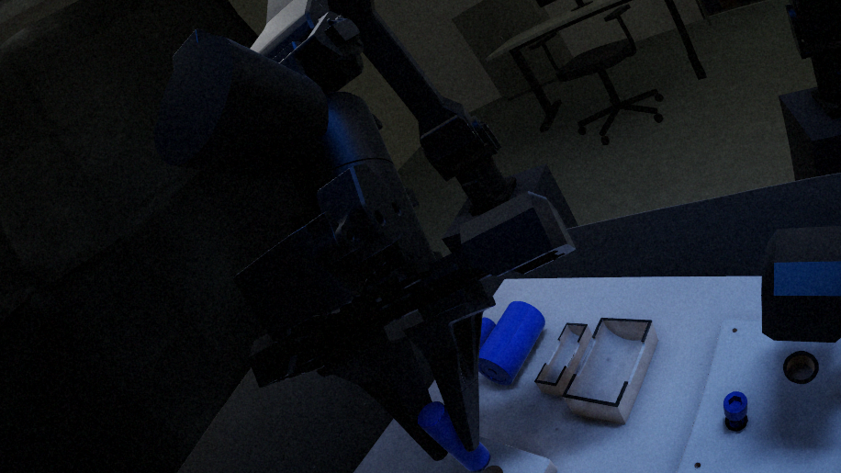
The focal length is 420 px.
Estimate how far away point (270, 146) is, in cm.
15.9
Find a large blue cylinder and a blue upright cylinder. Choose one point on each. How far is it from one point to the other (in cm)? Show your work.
Large blue cylinder: at (500, 361), depth ≈ 29.4 cm
Blue upright cylinder: at (431, 422), depth ≈ 20.1 cm
Offset across the image ≈ 5.1 cm
Depth offset = 29.4 - 20.1 = 9.3 cm
Straight-line distance = sqrt(offset across the image^2 + depth offset^2) = sqrt(5.1^2 + 9.3^2) = 10.6 cm
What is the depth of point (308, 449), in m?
0.408
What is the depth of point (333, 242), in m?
0.138
